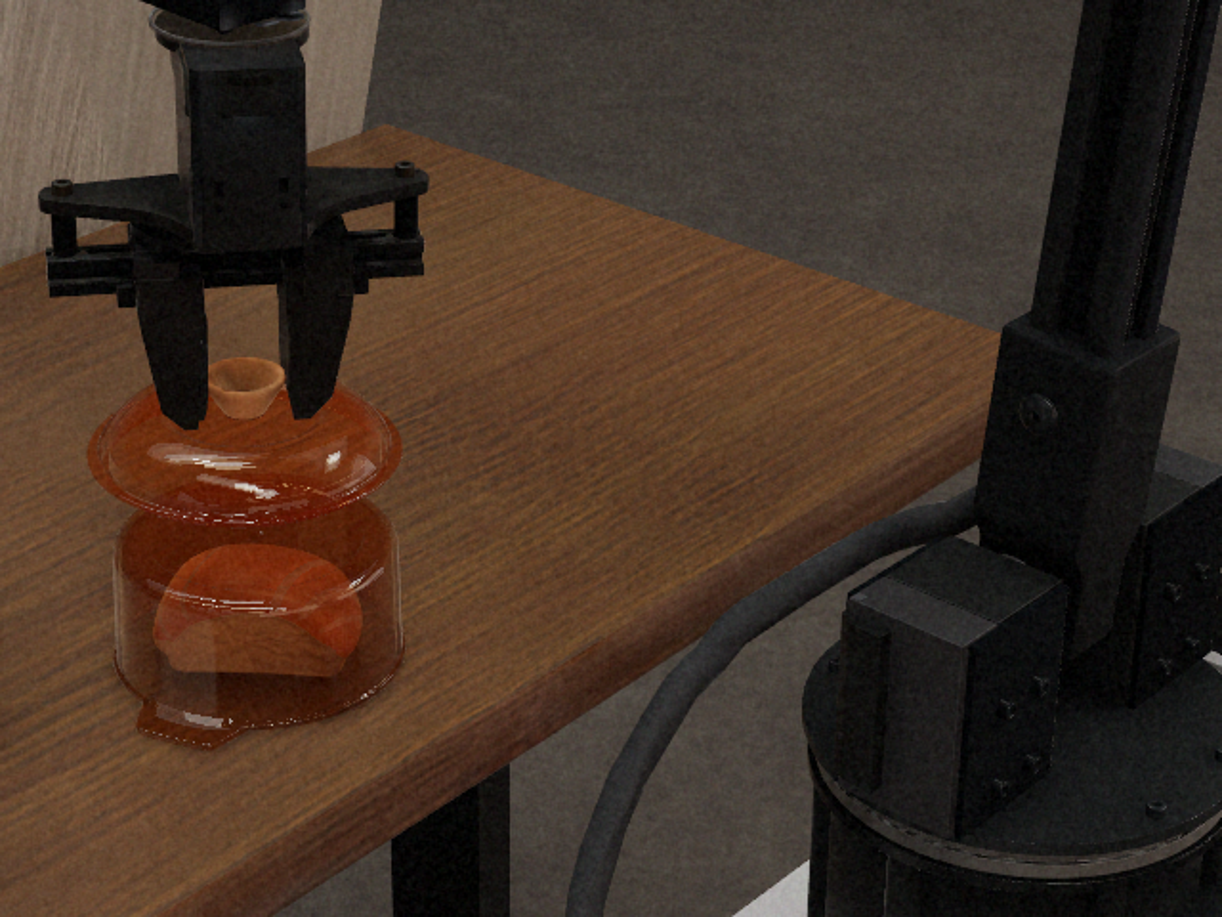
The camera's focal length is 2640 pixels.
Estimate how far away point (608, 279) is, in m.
1.01
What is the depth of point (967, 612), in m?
0.53
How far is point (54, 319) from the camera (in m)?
0.96
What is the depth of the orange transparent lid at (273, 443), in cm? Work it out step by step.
Physical span ≈ 8.8 cm
Edges: (87, 443), (402, 443)
Span in the image = 402 - 87 = 315 px
Distance = focal length × physical span / span in the image = 2640 × 8.8 / 315 = 73.8 cm
